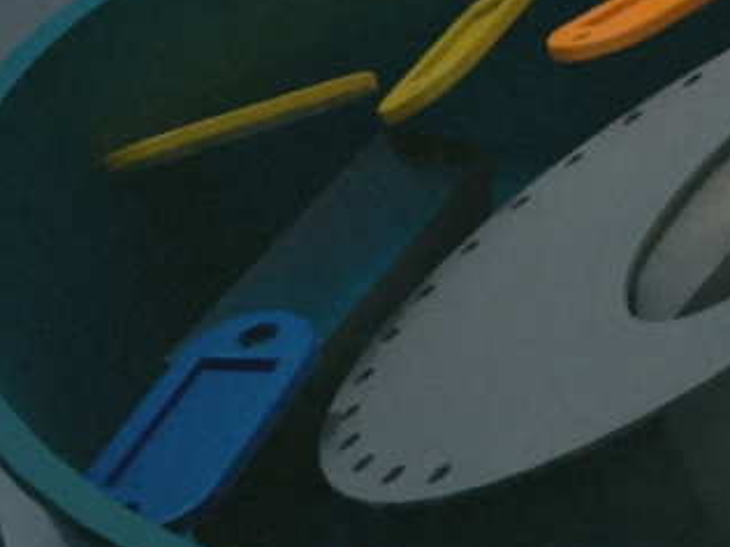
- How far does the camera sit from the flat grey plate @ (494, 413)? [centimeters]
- About 23.0 cm
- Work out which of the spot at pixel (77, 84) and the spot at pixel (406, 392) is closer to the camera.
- The spot at pixel (406, 392)
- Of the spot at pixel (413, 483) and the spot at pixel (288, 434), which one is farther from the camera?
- The spot at pixel (288, 434)
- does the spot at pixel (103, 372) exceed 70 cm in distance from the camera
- No
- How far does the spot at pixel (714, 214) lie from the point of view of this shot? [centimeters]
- About 24.7 cm
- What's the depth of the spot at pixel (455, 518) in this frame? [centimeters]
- About 24.2 cm
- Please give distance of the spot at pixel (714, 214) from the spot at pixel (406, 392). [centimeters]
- About 4.3 cm
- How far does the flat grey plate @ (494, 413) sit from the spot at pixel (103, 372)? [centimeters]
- About 8.9 cm
